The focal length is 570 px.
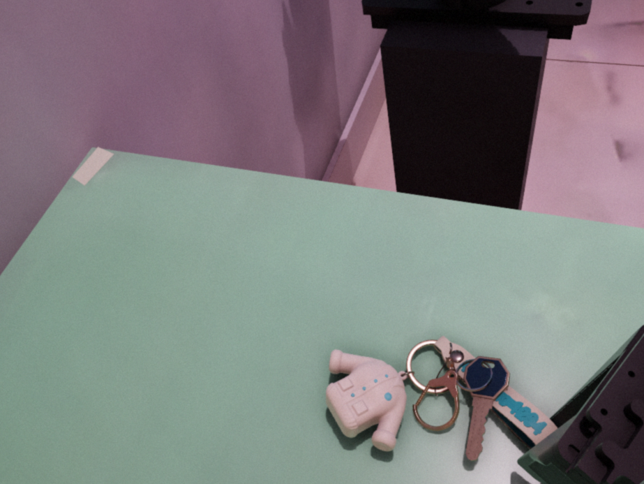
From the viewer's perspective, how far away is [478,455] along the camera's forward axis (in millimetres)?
289

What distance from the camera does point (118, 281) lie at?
41.0cm

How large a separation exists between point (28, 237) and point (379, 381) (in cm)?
30.8

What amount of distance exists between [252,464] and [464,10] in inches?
16.05

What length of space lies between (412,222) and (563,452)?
8.31 inches

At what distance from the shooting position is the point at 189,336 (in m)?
0.373

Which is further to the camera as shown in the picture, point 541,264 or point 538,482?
point 541,264

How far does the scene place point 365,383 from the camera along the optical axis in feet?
1.000

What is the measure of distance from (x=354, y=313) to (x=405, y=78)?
0.273 m

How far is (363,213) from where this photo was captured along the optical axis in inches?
15.91

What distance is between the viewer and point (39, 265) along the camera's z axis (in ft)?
1.421

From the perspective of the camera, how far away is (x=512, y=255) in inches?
14.28

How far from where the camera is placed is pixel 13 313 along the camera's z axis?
1.350 feet

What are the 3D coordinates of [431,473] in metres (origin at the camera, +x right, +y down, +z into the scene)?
(0.058, 0.122, 0.299)

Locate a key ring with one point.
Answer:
(349, 396)

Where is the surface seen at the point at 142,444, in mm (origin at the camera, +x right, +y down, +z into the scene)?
(-105, 119, 338)

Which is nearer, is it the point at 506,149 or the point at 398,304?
the point at 398,304

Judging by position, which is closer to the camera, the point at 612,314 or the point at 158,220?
the point at 612,314
